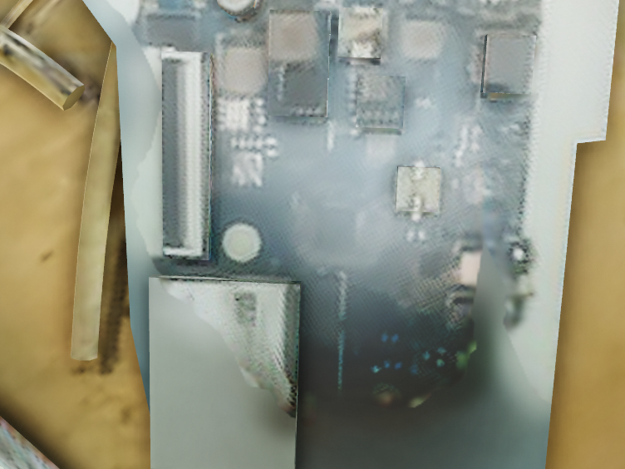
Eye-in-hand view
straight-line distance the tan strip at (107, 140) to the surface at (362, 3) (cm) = 4
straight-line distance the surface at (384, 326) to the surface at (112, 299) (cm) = 5
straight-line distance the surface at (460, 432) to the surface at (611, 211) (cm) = 4
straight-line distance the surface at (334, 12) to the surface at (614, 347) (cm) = 7
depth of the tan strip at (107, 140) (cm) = 11
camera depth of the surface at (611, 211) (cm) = 12
